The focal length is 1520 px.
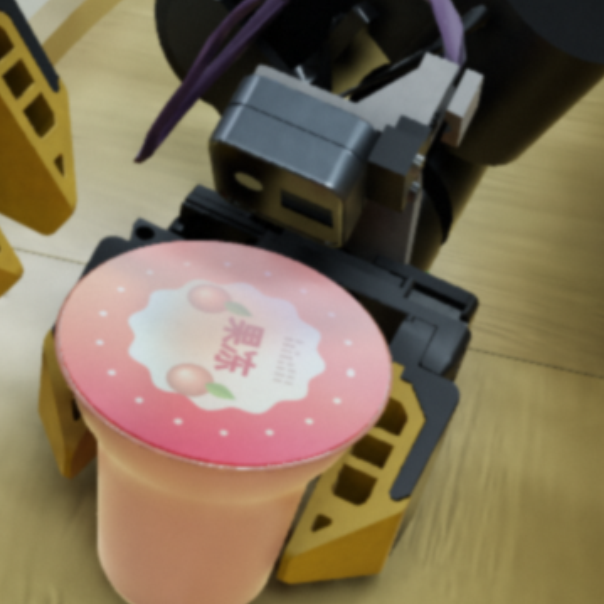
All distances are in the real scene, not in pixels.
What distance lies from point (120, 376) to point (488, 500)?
16.2 cm

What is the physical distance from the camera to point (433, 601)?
0.46 m

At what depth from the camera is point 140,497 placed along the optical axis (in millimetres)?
394

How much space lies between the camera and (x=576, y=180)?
650 mm

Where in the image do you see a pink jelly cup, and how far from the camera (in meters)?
(187,386), 0.379 meters

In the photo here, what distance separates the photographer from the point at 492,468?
50.4cm

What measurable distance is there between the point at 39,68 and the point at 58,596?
0.15 metres

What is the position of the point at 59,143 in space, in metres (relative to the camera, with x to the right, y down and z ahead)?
(-0.066, -0.043, 0.414)

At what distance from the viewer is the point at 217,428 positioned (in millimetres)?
370

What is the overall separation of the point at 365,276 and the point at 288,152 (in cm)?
6.8

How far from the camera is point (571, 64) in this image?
0.46 meters

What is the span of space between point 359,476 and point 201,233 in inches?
3.89

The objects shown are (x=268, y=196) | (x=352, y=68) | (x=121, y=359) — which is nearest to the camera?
(x=121, y=359)

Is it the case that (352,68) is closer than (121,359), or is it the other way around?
(121,359)

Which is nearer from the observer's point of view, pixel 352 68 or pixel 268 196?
pixel 268 196

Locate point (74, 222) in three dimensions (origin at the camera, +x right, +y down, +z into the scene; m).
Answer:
(-0.084, -0.029, 0.564)

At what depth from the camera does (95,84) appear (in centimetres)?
64.0

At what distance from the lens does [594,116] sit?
696 millimetres
